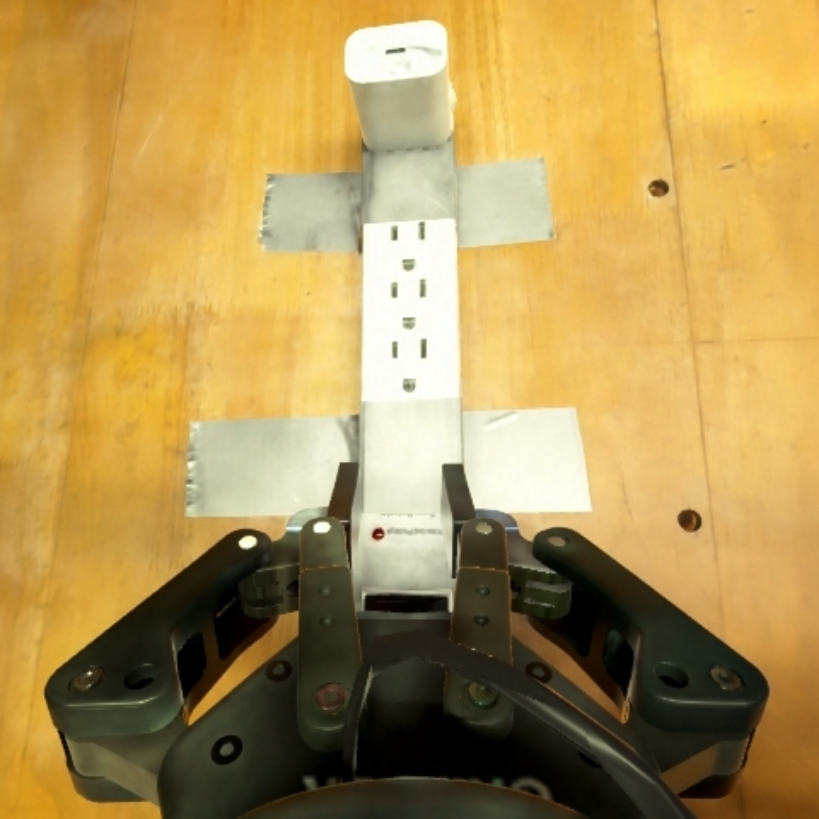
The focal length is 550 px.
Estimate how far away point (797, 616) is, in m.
0.22
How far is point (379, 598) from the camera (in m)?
0.21
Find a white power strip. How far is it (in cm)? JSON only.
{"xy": [412, 255], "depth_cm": 25.0}
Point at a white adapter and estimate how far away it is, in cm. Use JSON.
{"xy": [412, 110], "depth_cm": 23.7}
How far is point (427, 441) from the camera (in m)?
0.23
